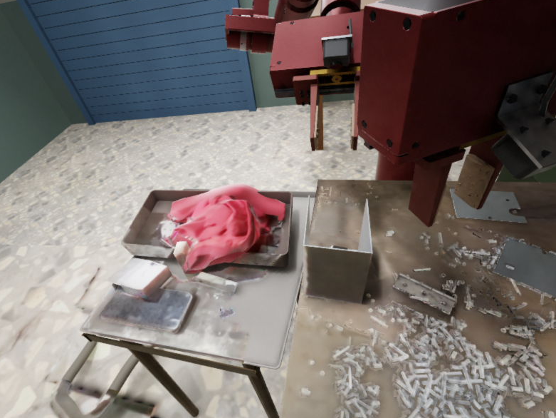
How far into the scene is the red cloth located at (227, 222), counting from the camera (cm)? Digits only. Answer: 49.9
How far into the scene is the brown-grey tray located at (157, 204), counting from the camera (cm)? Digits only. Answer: 72.0
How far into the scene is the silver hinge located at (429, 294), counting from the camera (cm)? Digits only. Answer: 34.0
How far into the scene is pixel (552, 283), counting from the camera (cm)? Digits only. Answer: 34.0
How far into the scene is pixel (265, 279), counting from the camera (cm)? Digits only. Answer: 57.2
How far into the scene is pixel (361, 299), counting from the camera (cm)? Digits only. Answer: 33.6
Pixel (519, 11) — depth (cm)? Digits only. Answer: 13.7
